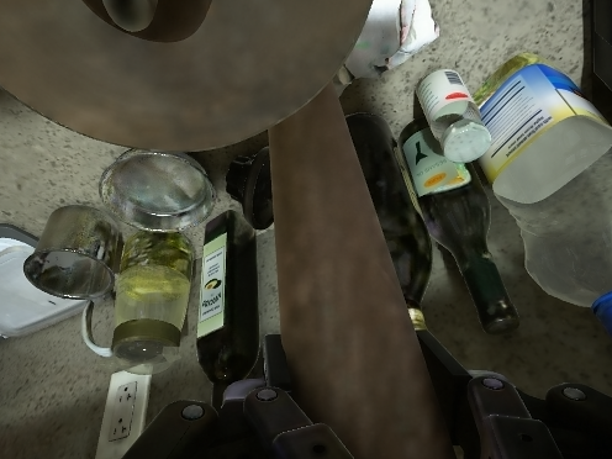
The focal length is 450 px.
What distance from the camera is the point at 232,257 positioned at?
1.780 feet

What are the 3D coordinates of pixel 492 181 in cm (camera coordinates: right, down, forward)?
(17.8, -4.6, 44.3)

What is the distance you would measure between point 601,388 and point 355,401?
1.120ft

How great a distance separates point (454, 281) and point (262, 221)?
21.5 centimetres

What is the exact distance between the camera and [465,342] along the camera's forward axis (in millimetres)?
434

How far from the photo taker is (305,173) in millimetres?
188

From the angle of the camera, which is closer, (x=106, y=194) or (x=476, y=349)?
(x=476, y=349)

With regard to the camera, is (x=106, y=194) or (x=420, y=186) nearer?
(x=420, y=186)

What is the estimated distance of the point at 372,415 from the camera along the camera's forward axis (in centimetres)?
11.8

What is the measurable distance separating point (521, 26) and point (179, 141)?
0.416 metres

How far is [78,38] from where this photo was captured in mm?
118

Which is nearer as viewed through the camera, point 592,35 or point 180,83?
point 180,83

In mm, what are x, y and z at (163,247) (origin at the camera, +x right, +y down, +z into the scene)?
(-186, 23, 581)

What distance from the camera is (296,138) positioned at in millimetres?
206

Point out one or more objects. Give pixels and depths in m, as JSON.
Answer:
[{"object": "bowl", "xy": [127, 181], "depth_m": 0.533}, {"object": "pitcher", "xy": [143, 269], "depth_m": 0.555}, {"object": "large plastic bottle", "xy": [554, 146], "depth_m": 0.388}, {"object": "dark oil bottle", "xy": [233, 322], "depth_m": 0.489}]

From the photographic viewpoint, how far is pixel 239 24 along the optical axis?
0.119 metres

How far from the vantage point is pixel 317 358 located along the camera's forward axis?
131mm

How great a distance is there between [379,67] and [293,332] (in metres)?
0.374
